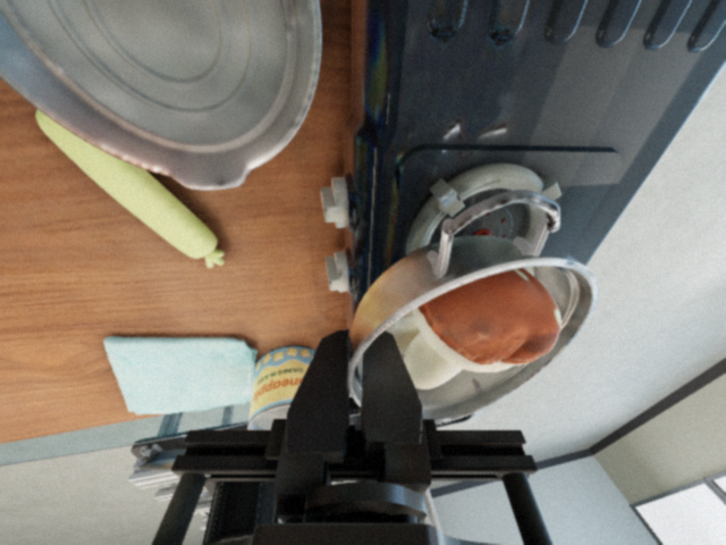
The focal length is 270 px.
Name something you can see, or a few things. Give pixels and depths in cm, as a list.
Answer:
- light teal folded cloth [197,380]: 24.2 cm

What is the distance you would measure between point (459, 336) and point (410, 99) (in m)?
0.090

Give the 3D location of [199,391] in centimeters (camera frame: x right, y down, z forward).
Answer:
(-15.5, 11.2, 25.1)

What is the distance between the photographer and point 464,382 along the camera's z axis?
144 millimetres

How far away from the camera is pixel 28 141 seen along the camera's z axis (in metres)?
0.123

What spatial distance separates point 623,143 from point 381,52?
0.432 feet

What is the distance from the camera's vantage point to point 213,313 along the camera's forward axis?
0.680 ft

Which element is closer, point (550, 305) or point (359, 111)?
point (550, 305)

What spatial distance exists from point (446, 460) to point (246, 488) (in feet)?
1.349

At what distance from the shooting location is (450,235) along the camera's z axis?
7.1 centimetres

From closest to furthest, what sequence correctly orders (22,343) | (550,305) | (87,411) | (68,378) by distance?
(550,305) → (22,343) → (68,378) → (87,411)

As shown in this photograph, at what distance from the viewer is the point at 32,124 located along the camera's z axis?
119mm

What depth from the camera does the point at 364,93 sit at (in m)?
0.109

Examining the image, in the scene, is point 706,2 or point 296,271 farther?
point 296,271

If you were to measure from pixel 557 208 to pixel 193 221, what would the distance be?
6.56 inches

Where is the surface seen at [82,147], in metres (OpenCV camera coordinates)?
(-0.123, -0.055, 0.117)

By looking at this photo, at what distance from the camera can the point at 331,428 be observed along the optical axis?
7.2cm

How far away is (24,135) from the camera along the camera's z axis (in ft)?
0.397
